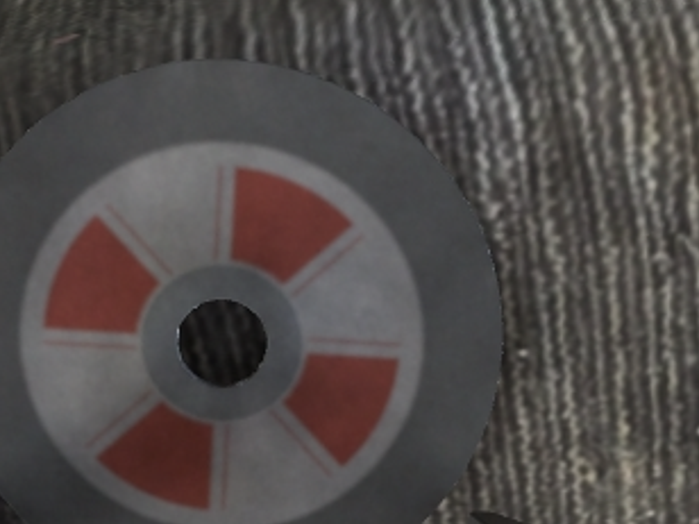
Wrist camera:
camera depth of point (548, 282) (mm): 139
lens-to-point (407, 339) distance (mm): 135
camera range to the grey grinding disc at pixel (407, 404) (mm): 138
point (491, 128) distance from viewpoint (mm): 131
